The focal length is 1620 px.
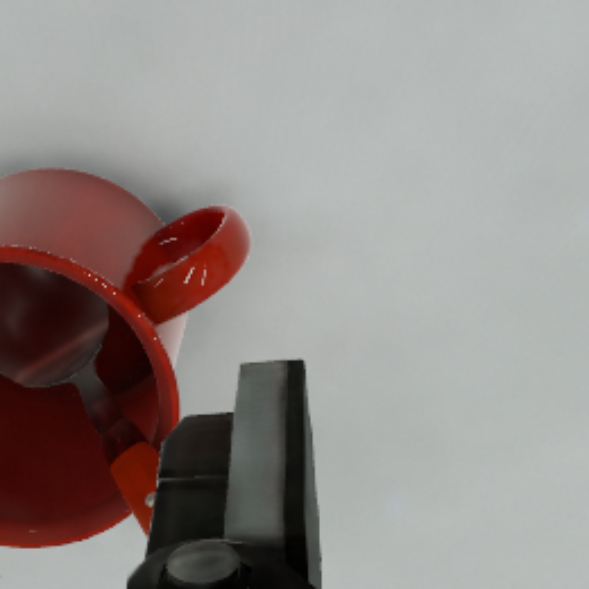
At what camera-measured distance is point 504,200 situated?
491 mm

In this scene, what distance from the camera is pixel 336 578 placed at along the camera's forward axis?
1.796 ft

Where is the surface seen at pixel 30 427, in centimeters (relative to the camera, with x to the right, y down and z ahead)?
(-8.2, 4.1, 50.2)

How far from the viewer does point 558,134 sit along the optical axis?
48.2 cm

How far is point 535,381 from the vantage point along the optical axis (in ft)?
1.687

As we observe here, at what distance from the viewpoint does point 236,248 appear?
1.460 ft

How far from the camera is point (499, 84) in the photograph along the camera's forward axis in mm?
477

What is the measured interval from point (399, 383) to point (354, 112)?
0.299 ft

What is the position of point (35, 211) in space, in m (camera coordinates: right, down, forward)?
(-0.073, -0.023, 0.454)

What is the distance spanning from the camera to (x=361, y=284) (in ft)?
1.653

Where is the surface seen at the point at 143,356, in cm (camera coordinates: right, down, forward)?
(-4.8, 2.0, 51.6)

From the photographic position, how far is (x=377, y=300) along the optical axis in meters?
0.506

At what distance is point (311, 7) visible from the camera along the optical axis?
1.544ft
